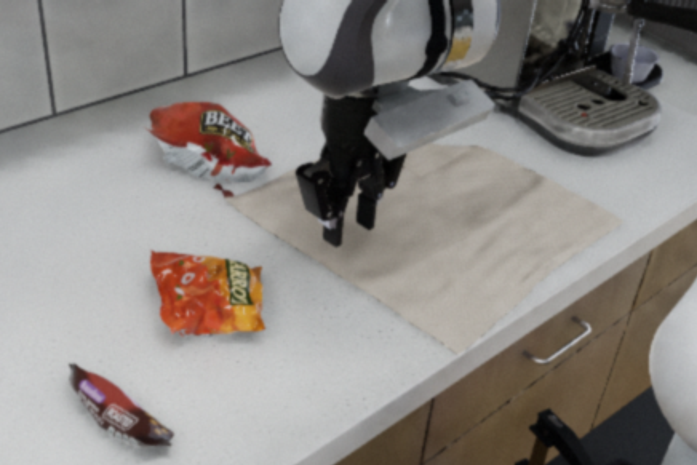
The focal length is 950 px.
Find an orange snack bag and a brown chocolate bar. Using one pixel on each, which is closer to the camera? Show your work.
Orange snack bag: pixel (194, 310), depth: about 88.0 cm
Brown chocolate bar: pixel (130, 419), depth: about 77.8 cm
Compare the depths: 77.8 < 88.0
Closer: brown chocolate bar
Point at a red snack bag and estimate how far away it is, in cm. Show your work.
Location: (216, 138)
Edges: (150, 113), (266, 168)
Size in pixels = sqrt((266 - 150)^2 + (168 - 113)^2) = 128 px
Real size: about 15.4 cm
Distance = focal length * real size / size in pixels = 950 * 15.4 / 128 = 114.3 cm
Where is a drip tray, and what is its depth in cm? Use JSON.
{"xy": [582, 143], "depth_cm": 123.5}
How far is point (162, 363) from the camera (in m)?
0.870
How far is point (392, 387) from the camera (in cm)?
87.7
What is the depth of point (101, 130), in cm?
118.7
